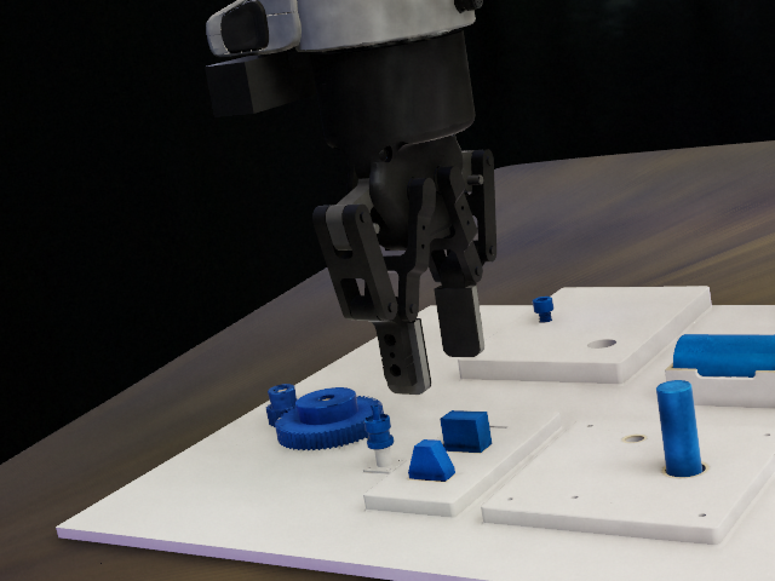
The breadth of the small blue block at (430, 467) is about 2.0 cm.
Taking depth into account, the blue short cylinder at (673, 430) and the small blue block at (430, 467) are 11.9 cm apart.
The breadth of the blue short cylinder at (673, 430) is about 1.6 cm.
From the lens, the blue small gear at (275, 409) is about 80.0 cm away.
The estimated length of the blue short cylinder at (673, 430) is 4.3 cm.
